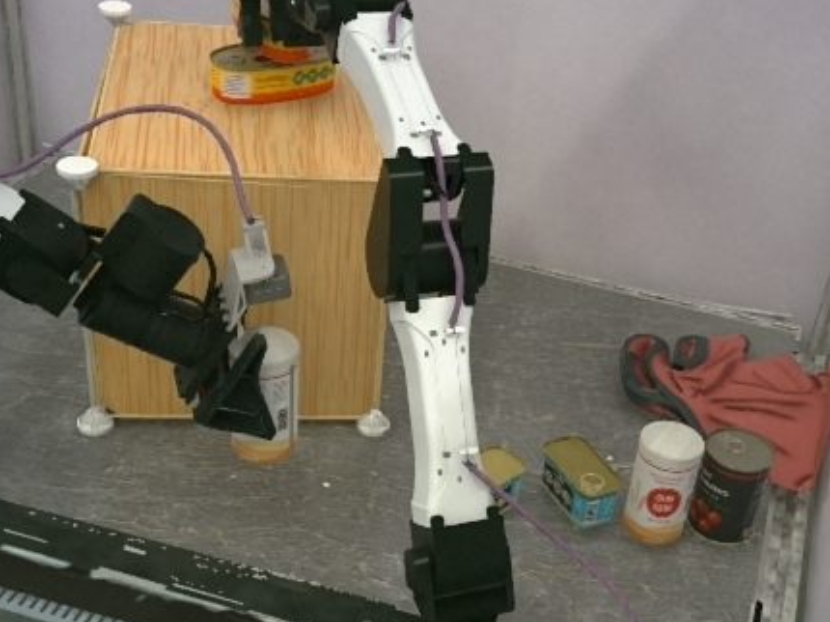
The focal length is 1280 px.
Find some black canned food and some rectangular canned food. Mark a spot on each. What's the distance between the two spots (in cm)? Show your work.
Black canned food: pixel (709, 512), depth ≈ 134.7 cm
Rectangular canned food: pixel (574, 493), depth ≈ 134.5 cm
Gap in the image plane ≈ 14.3 cm
Depth gap = 134.7 − 134.5 = 0.2 cm
Distance = √(gap in the image plane² + depth gap²) = √(14.3² + 0.2²) = 14.3 cm
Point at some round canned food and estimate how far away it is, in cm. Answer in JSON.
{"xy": [280, 412], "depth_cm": 121.5}
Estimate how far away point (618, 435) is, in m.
1.501
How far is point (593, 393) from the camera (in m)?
1.565
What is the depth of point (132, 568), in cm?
123.0
